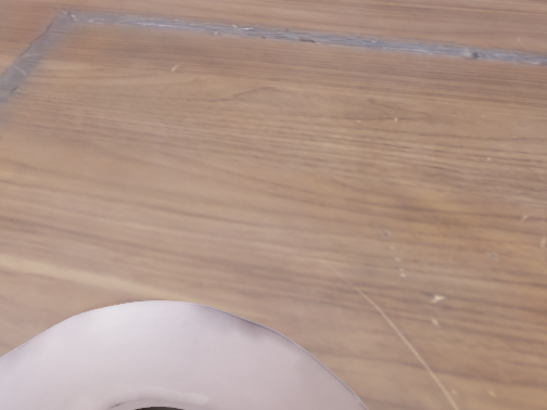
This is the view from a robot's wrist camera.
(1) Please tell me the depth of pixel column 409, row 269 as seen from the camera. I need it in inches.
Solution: 8.2in
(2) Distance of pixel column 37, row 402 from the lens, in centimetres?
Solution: 5.7cm
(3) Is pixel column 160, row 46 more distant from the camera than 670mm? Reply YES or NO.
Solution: NO
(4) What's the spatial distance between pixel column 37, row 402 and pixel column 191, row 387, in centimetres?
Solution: 2.3cm
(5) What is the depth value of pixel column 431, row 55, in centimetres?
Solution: 36.1cm
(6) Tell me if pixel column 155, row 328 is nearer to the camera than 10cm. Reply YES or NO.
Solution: YES
